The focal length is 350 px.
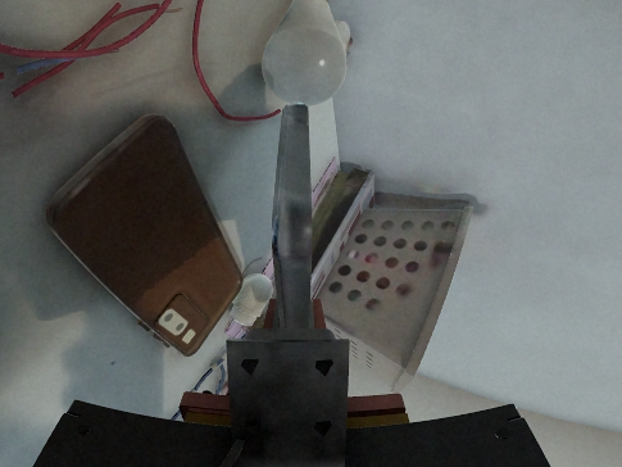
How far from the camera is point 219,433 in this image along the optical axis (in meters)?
0.08

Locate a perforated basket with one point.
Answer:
[387,284]

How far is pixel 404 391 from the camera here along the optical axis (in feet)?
3.30

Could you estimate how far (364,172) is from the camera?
383mm

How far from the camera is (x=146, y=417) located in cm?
8.5

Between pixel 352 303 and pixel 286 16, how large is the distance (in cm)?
25.5

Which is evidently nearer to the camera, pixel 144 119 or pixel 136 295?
pixel 144 119

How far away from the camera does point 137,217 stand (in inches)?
6.33

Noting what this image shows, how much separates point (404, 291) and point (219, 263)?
17.5 cm

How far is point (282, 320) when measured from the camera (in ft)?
0.41

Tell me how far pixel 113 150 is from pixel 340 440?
0.14 meters

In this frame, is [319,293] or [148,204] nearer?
[148,204]

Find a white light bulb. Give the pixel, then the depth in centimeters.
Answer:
(312,76), 19.1 centimeters

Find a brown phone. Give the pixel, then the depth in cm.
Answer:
(131, 198), 15.3 cm

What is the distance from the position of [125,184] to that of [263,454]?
130mm

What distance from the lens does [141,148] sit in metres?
0.15

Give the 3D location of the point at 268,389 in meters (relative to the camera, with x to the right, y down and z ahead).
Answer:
(-0.009, 0.035, 0.073)

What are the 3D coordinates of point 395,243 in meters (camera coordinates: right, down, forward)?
(0.088, 0.011, 0.356)

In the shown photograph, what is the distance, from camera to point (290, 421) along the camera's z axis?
0.241ft
